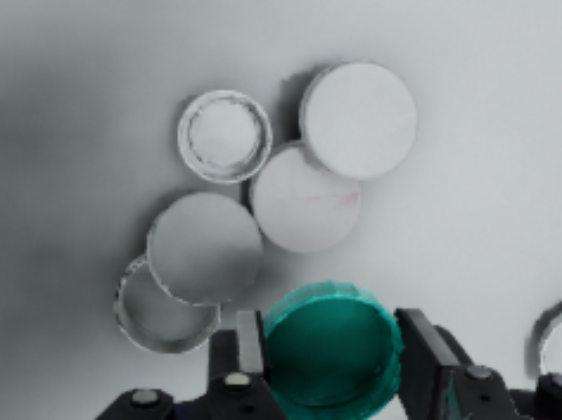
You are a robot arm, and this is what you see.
In this image, the depth of the disc at (214, 259) is roughly 20.9 cm.
A gripper closing on the disc at (214, 259) needs an opening of about 4.0 cm.
